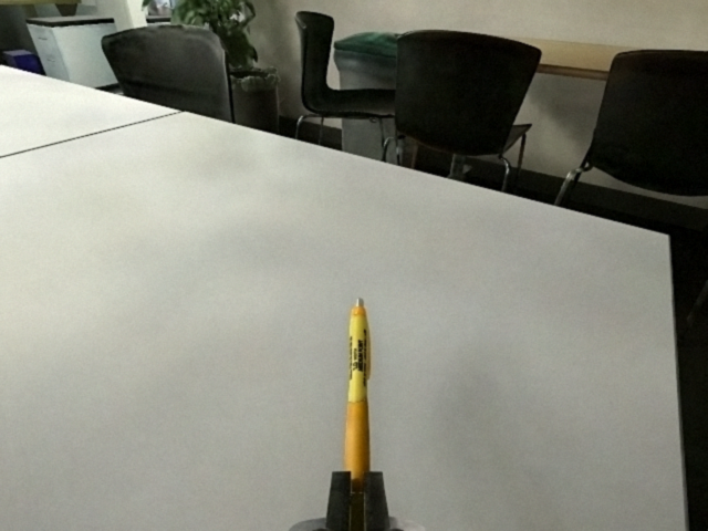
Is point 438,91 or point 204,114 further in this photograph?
point 438,91

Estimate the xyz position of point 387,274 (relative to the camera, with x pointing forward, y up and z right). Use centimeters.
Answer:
(34.0, -0.8, 2.9)

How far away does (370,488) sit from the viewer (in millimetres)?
139

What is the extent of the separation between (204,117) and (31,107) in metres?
0.319

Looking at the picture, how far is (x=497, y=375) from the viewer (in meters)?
0.255

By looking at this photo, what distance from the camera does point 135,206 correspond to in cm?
42.4

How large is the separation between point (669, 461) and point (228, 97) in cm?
108.0

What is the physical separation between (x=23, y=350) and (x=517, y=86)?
134.0cm

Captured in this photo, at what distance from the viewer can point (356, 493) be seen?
148 mm

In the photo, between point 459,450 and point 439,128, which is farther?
point 439,128

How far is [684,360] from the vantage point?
4.056 feet

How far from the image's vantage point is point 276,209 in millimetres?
429

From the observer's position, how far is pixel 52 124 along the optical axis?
2.097ft

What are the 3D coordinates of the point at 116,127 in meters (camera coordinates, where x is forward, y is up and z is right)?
(0.637, 0.223, -0.384)

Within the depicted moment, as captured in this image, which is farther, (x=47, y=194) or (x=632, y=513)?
(x=47, y=194)

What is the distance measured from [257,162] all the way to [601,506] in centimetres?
50.0

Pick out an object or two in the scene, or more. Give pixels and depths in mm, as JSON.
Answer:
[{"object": "chair", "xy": [445, 100], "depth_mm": 1308}]

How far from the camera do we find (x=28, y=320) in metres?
0.282
